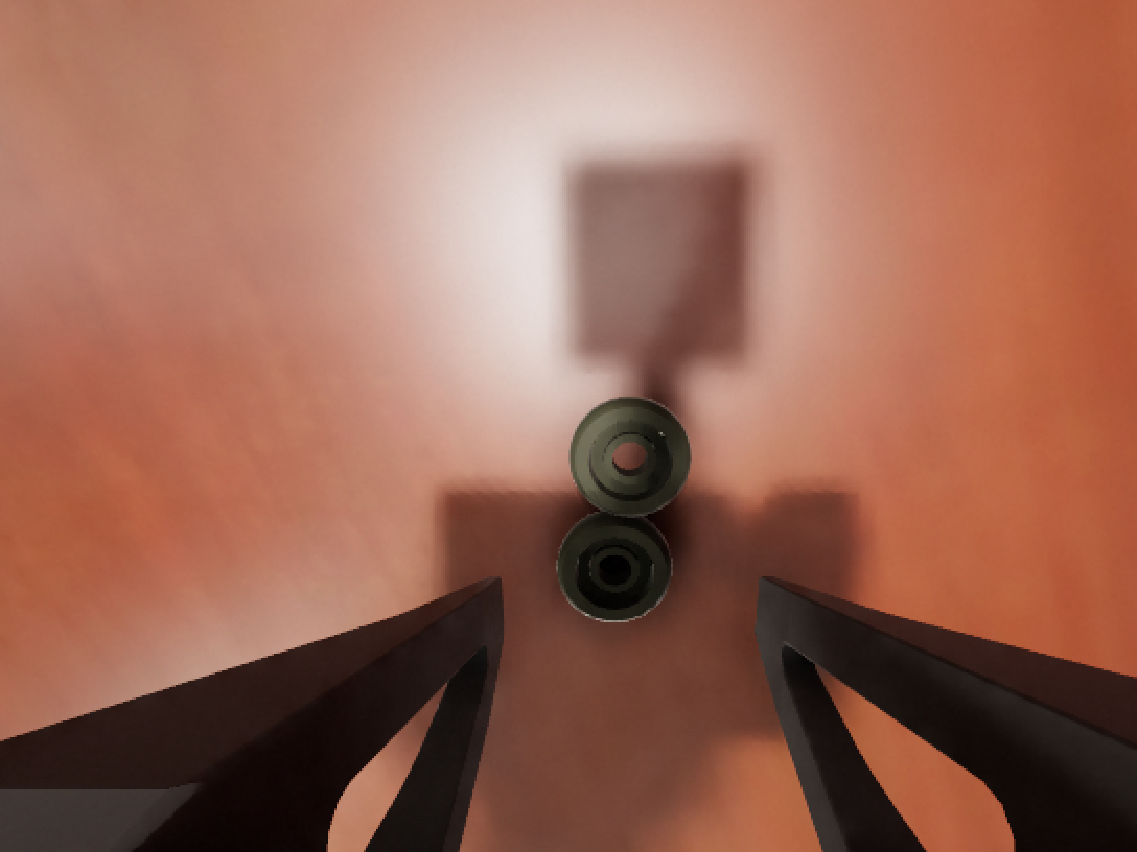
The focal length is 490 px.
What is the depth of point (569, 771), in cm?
14.0
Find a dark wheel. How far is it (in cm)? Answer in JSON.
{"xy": [577, 554], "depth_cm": 11.6}
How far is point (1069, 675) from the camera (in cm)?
4.5
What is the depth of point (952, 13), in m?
0.097
